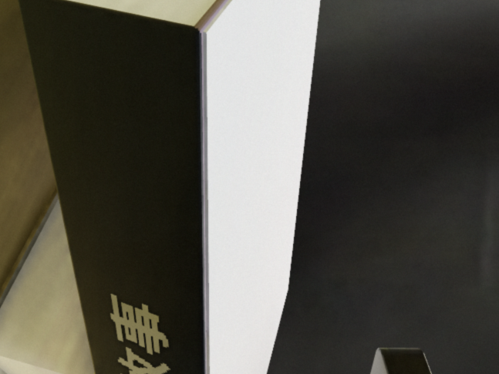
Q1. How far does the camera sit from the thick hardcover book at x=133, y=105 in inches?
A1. 3.8 inches.

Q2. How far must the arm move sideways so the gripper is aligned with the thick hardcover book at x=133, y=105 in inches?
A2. Left 0.2 inches.

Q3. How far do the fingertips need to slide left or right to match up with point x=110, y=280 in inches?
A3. Left 0.6 inches.

